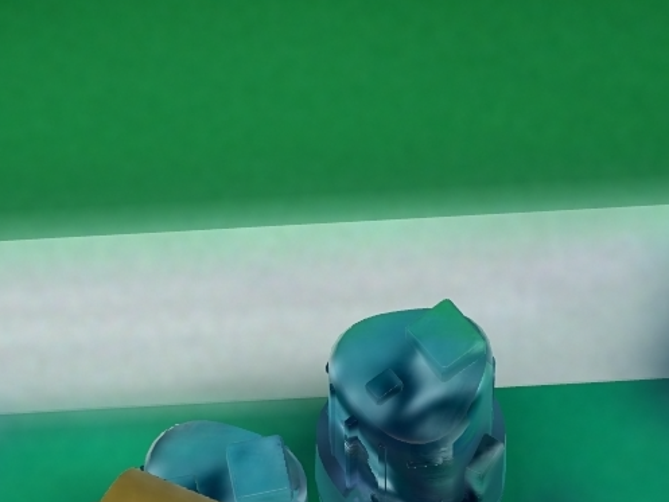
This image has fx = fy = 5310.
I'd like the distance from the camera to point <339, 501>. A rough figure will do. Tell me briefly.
Point <339, 501> sits about 123 cm away.
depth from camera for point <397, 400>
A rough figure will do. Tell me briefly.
Looks like 119 cm.
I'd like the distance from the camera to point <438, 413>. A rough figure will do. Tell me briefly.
119 cm, roughly.
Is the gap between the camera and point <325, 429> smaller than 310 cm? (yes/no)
yes
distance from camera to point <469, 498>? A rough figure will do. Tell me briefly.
123 cm or so.
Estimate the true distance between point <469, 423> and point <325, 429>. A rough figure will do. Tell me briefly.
It's about 5 cm.
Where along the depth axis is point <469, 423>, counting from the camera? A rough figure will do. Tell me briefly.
Roughly 120 cm from the viewpoint.
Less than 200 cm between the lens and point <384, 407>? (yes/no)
yes
